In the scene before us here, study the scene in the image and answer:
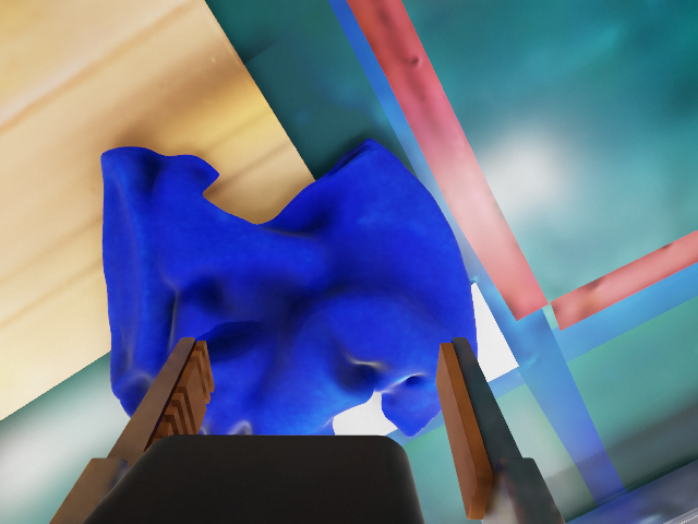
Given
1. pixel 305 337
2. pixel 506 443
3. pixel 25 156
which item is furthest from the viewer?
pixel 25 156

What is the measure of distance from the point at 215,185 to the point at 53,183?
56 mm

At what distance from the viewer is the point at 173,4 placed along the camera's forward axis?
5.83 inches

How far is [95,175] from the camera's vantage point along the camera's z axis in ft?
0.534

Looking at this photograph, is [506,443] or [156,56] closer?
[506,443]

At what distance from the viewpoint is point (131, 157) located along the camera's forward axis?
0.155 metres

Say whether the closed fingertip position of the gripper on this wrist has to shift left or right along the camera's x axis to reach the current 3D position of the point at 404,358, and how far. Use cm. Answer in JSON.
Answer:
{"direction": "right", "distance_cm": 2.5}

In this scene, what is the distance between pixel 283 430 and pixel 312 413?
11 millimetres

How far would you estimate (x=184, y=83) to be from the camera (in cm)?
15.6

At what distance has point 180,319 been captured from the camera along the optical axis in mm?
153

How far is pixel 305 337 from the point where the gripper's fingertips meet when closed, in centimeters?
1.7

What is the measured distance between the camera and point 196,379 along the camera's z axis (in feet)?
0.354

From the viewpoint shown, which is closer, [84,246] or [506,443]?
[506,443]

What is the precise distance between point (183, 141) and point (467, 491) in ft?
0.466

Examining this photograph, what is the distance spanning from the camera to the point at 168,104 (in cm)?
15.8

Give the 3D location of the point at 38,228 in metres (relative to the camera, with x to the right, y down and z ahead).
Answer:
(-0.115, -0.012, 0.167)

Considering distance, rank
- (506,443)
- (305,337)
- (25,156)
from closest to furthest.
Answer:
(506,443), (305,337), (25,156)

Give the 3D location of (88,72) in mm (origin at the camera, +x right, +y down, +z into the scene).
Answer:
(-88, -64, 152)

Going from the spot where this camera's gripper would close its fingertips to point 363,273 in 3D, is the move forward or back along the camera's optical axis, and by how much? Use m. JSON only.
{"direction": "forward", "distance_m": 0.042}

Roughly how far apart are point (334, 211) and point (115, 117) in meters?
0.083

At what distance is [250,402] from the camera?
151 millimetres

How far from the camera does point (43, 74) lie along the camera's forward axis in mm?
150

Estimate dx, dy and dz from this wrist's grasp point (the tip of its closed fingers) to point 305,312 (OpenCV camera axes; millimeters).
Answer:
(-7, -11, 21)

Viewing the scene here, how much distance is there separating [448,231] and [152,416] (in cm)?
12.4

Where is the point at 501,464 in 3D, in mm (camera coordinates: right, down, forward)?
(27, 36, 79)
